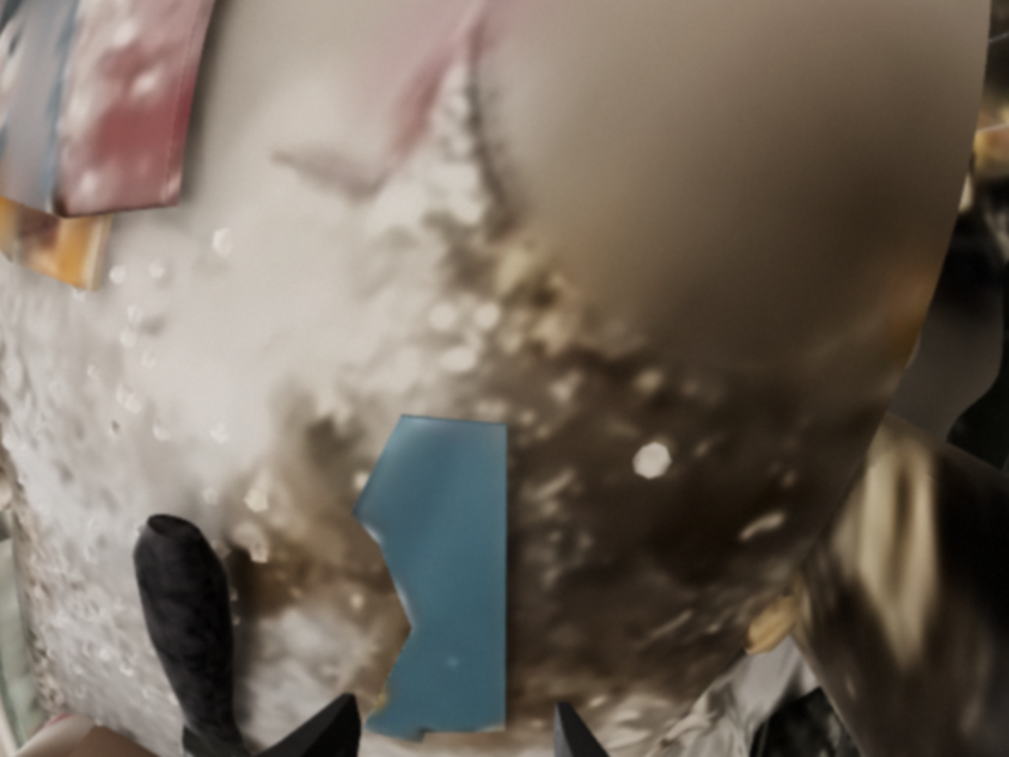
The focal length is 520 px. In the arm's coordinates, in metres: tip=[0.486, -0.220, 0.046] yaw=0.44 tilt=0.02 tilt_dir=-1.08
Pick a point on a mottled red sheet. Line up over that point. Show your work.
Mottled red sheet: at (67, 123)
Where the gripper would land: (461, 652)
Error right in the picture: about -0.113 m
Error up in the picture: about 0.156 m
Picture right, in the arm's axes = (cos(yaw), sin(yaw)) = (cos(0.44), sin(0.44)) = (0.905, 0.426)
Picture up, in the arm's axes = (-sin(yaw), cos(yaw)) = (-0.426, 0.905)
Move = error right * picture right + error up * picture up = -0.113 * (0.905, 0.426) + 0.156 * (-0.426, 0.905) = (-0.169, 0.093) m
Target = tip + move = (0.486, -0.220) + (-0.169, 0.093) = (0.317, -0.127) m
Length of the move = sqrt((-0.169)^2 + 0.093^2) = 0.193 m
Lined up before the move (within 0.02 m)? 0.193 >= 0.02, so no
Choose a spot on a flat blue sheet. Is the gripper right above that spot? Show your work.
Flat blue sheet: at (451, 506)
Where the gripper would land: (461, 652)
Error right in the picture: about -0.001 m
Error up in the picture: about 0.049 m
Picture right, in the arm's axes = (cos(yaw), sin(yaw)) = (cos(0.44), sin(0.44)) = (0.905, 0.426)
Picture up, in the arm's axes = (-sin(yaw), cos(yaw)) = (-0.426, 0.905)
Move = error right * picture right + error up * picture up = -0.001 * (0.905, 0.426) + 0.049 * (-0.426, 0.905) = (-0.022, 0.044) m
Target = tip + move = (0.486, -0.220) + (-0.022, 0.044) = (0.464, -0.176) m
Length of the move = sqrt((-0.022)^2 + 0.044^2) = 0.049 m
Lined up (within 0.02 m)? 0.049 >= 0.02, so no
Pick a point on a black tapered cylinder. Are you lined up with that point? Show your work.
Black tapered cylinder: at (196, 646)
Where the gripper would land: (461, 652)
Error right in the picture: about -0.076 m
Error up in the picture: about 0.006 m
Picture right, in the arm's axes = (cos(yaw), sin(yaw)) = (cos(0.44), sin(0.44)) = (0.905, 0.426)
Picture up, in the arm's axes = (-sin(yaw), cos(yaw)) = (-0.426, 0.905)
Move = error right * picture right + error up * picture up = -0.076 * (0.905, 0.426) + 0.006 * (-0.426, 0.905) = (-0.071, -0.027) m
Target = tip + move = (0.486, -0.220) + (-0.071, -0.027) = (0.415, -0.247) m
Length of the move = sqrt((-0.071)^2 + (-0.027)^2) = 0.076 m
Lined up (within 0.02 m)? 0.076 >= 0.02, so no
